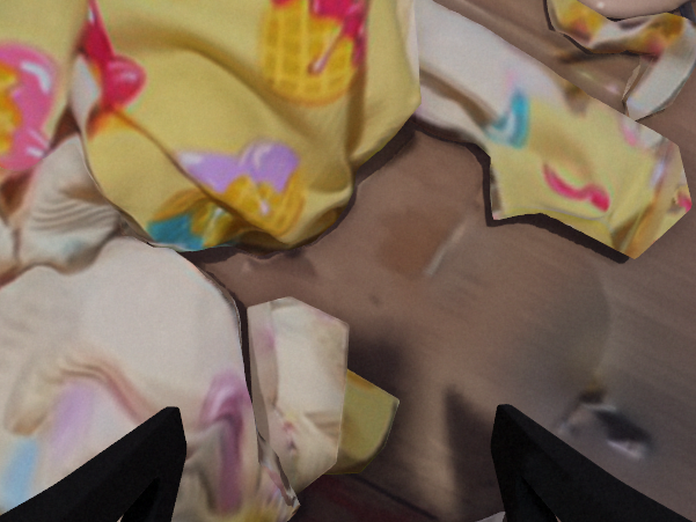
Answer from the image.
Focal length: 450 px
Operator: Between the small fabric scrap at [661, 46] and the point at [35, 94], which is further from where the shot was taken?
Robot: The small fabric scrap at [661, 46].
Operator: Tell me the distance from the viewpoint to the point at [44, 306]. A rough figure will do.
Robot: Around 17 centimeters.
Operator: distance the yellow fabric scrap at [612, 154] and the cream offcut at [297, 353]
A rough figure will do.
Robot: Around 16 centimeters.
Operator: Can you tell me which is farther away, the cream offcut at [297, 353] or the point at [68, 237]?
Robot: The cream offcut at [297, 353].
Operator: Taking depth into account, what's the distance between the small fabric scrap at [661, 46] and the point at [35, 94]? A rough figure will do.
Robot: Around 27 centimeters.
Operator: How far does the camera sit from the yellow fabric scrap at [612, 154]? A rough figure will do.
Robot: Around 18 centimeters.
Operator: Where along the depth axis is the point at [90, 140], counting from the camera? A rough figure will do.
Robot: Around 15 centimeters.
